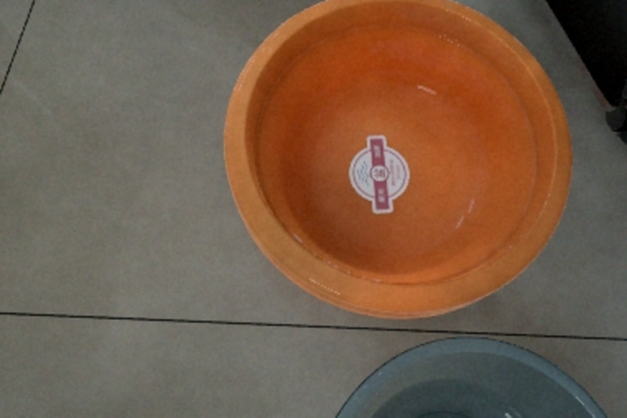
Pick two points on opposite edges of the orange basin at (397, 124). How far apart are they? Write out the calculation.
Real size ≈ 29.4 cm
Edges: (224, 152), (572, 152)
Apparent size = 572 - 224 = 348 px
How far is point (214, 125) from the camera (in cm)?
57.8
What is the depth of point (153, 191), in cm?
54.0
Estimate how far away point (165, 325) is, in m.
0.488
